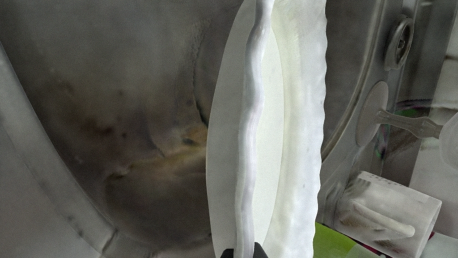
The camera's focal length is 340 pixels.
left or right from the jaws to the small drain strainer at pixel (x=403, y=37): right
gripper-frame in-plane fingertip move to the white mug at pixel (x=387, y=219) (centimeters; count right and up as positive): +15, -14
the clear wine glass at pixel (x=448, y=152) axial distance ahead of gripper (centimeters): 21
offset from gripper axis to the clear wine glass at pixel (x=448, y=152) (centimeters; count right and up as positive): +21, -7
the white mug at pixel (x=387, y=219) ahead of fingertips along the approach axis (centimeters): 20
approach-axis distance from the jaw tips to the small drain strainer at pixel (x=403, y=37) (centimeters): 32
